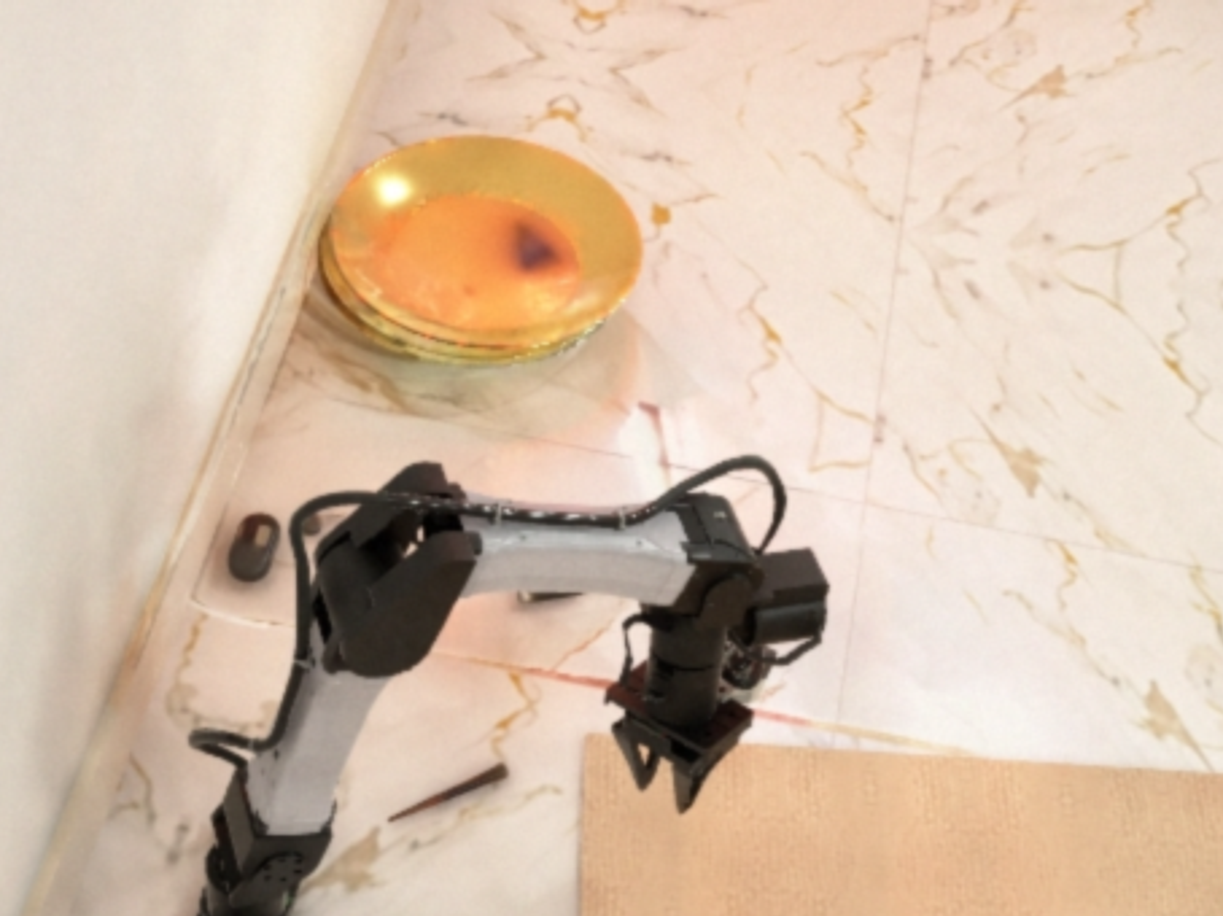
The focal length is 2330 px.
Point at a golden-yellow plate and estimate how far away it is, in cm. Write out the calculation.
Position in the image: (418, 254)
Opposite edges: (328, 242), (640, 242)
Size in the image = 640 - 328 = 312 px
Actual size ~ 31.2 cm
Depth = focal length * actual size / size in the image = 2330 * 31.2 / 312 = 233.0 cm
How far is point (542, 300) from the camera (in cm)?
231.6
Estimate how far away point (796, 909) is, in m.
1.915
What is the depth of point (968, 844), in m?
1.975
